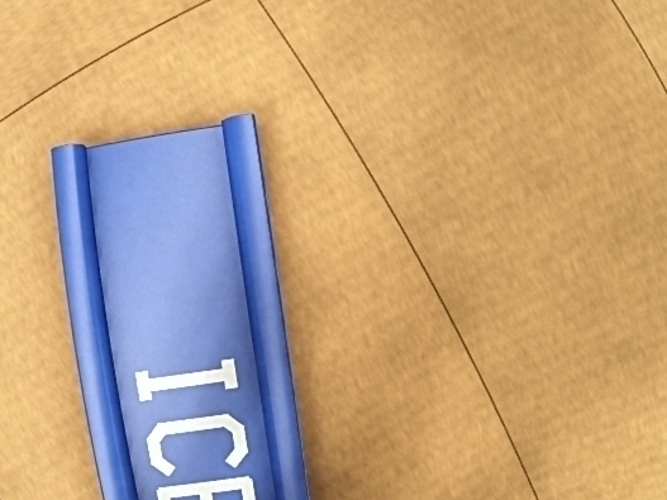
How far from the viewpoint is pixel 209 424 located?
0.160 m

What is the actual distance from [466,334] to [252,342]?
0.070 meters

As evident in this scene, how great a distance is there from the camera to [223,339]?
0.163 metres

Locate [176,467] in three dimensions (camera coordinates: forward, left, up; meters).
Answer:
(0.158, 0.047, -0.065)

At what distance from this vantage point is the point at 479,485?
181 millimetres

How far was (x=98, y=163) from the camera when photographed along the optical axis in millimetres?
162

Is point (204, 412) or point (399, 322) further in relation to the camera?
point (399, 322)

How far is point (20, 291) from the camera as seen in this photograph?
16.3cm

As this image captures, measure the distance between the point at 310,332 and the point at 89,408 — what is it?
0.234ft

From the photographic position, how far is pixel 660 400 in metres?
0.164

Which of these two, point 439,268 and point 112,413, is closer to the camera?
point 112,413

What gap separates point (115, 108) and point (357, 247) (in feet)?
0.295

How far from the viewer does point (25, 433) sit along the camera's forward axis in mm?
159

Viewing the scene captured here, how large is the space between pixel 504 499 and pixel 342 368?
0.076m

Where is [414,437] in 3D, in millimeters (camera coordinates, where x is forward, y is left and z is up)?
(179, -27, -60)

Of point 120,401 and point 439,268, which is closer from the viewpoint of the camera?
point 120,401

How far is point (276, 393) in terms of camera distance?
15.8 centimetres

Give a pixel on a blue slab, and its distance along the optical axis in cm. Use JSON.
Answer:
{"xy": [213, 420], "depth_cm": 16.1}
